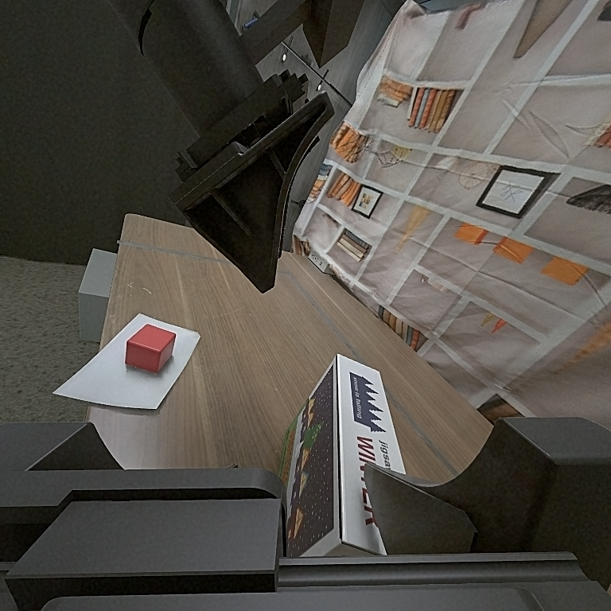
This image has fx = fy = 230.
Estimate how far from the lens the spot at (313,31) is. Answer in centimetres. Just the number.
15.5
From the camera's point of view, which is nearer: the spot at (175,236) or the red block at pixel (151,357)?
red block at pixel (151,357)
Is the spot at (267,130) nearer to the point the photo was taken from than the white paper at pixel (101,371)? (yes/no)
yes
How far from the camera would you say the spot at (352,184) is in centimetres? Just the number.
92.1
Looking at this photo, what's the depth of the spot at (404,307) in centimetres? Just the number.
72.6
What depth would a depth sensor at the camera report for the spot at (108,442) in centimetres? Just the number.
23.1
